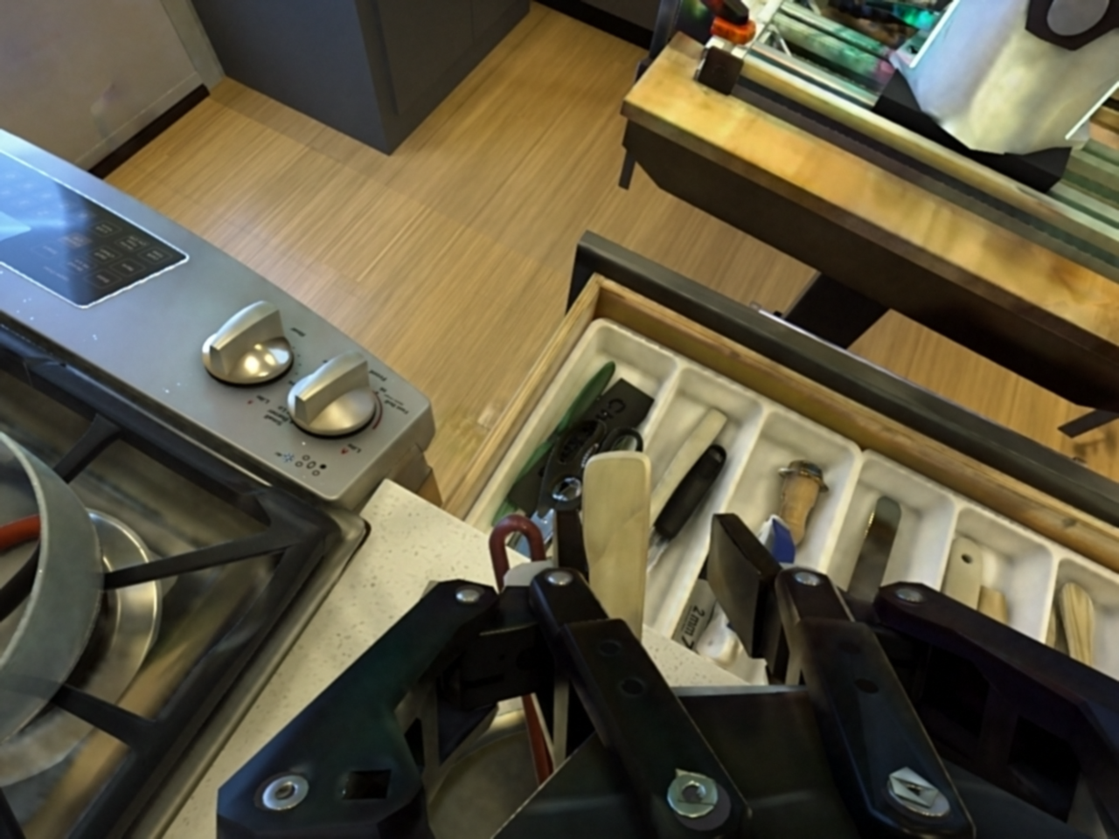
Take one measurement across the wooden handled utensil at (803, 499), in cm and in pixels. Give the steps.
True size: about 7.2 cm
Edges: (803, 459), (803, 536)
Size in the image = 536 - 459 = 77 px
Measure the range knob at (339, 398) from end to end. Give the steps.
True size: about 5.4 cm
Edges: (292, 422), (369, 384)
Size in the image = sqrt((369 - 292)^2 + (422 - 384)^2) = 86 px
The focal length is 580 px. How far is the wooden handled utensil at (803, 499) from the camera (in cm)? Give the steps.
Depth = focal length * true size / size in the image = 580 * 7.2 / 77 = 54.2 cm
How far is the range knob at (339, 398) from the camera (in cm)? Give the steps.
Depth = focal length * true size / size in the image = 580 * 5.4 / 86 = 36.4 cm
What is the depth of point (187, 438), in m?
0.37
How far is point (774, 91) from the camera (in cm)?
57.2
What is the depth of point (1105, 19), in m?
0.42
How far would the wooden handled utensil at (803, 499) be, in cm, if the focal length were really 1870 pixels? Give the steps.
Depth = focal length * true size / size in the image = 1870 * 7.2 / 77 = 174.9 cm
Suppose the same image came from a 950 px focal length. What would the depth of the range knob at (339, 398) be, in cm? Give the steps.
Depth = focal length * true size / size in the image = 950 * 5.4 / 86 = 59.7 cm
